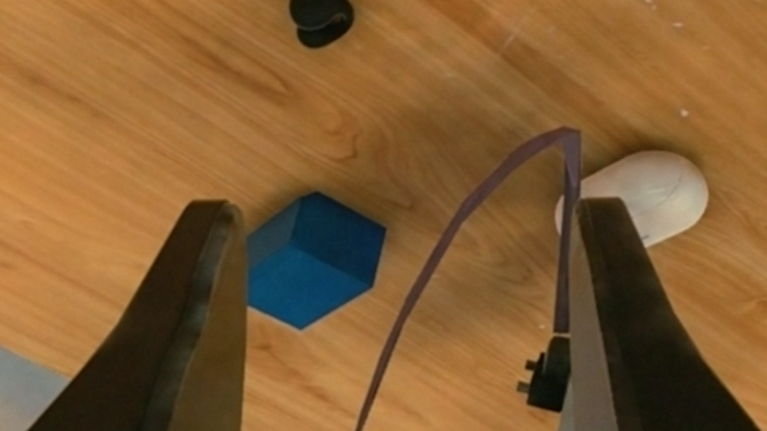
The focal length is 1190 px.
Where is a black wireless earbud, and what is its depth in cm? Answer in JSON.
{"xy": [311, 6], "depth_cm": 41.3}
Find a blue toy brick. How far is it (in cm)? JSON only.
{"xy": [316, 238], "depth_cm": 51.4}
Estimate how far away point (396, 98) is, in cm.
46.6
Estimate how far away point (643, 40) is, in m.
0.418
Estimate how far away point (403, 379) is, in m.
0.663
